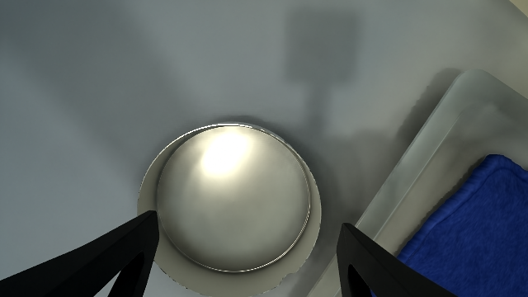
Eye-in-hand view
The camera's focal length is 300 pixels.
1. Which is nearer the gripper, the spot at pixel <299, 96> or the spot at pixel <59, 186>? Format: JSON
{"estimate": "spot at pixel <299, 96>"}
2. How far ahead along the tool axis is the spot at pixel <27, 183> from the TCP (centimetres)? No need to be exact. Format: JSON
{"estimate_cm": 9}
3. sideways offset the spot at pixel <27, 183> vs gripper
Answer in centimetres. No need to be exact. Format: JSON Count right as positive.
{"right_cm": -16}
